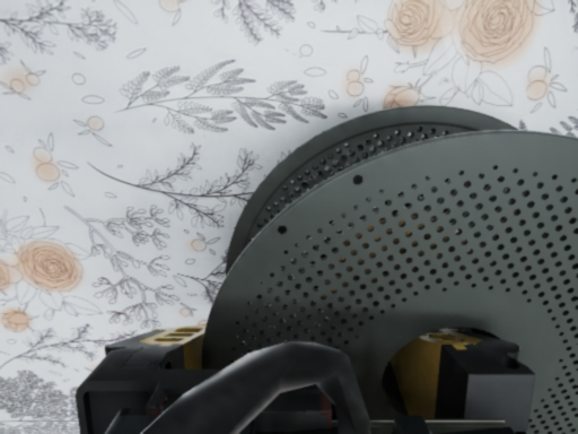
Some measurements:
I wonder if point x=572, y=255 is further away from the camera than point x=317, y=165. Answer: No.
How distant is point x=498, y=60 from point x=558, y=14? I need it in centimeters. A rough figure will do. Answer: 3
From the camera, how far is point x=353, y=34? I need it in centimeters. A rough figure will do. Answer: 17
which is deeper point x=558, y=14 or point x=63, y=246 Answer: point x=63, y=246
